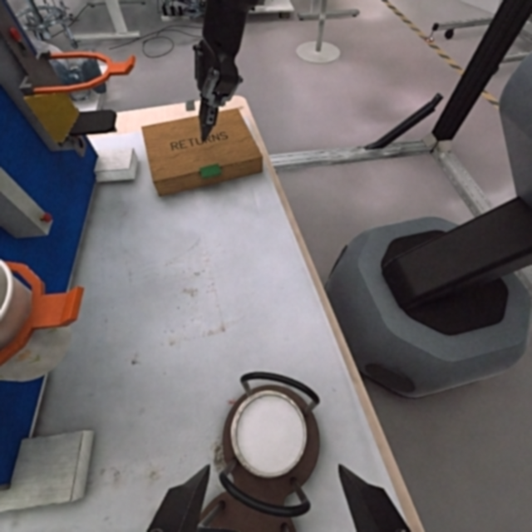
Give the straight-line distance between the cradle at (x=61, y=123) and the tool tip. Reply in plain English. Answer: Estimated at 40.9 cm.
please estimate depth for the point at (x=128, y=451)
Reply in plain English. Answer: Its depth is about 31.8 cm.
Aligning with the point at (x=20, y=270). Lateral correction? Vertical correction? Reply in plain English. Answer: Roughly 17.0 cm to the left and 11.4 cm up.
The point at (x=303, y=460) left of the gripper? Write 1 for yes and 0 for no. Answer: 0
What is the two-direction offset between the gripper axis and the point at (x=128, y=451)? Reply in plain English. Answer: The in-plane displacement from the gripper axis to the point at (x=128, y=451) amounts to 15.7 cm to the left and 7.1 cm down.
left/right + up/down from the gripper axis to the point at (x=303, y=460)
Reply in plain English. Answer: The sideways and vertical offset from the gripper's axis to the point at (x=303, y=460) is 3.6 cm to the right and 7.4 cm down.
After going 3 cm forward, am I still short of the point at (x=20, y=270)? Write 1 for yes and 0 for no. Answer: 0
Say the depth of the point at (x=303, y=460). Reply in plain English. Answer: Its depth is about 30.4 cm.
